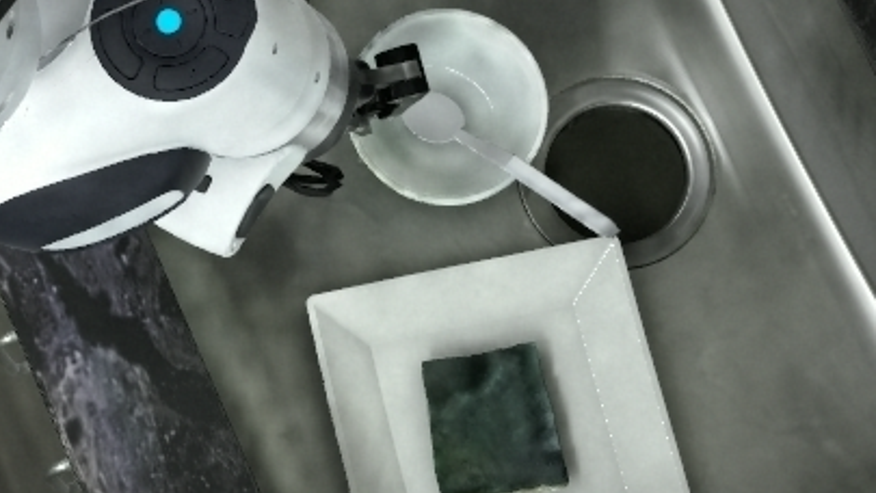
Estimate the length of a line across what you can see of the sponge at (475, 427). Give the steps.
Actual size ≈ 7.1 cm
Endpoints: (430, 436), (553, 414)
Apparent size = √((553 − 430)² + (436 − 414)²) = 125 px
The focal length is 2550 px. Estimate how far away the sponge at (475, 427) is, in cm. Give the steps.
Depth = focal length × actual size ÷ apparent size = 2550 × 7.1 ÷ 125 = 144.8 cm
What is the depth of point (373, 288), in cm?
147.7
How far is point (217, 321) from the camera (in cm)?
149.4
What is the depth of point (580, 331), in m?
1.484
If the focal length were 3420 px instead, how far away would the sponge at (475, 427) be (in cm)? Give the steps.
Depth = focal length × actual size ÷ apparent size = 3420 × 7.1 ÷ 125 = 194.3 cm
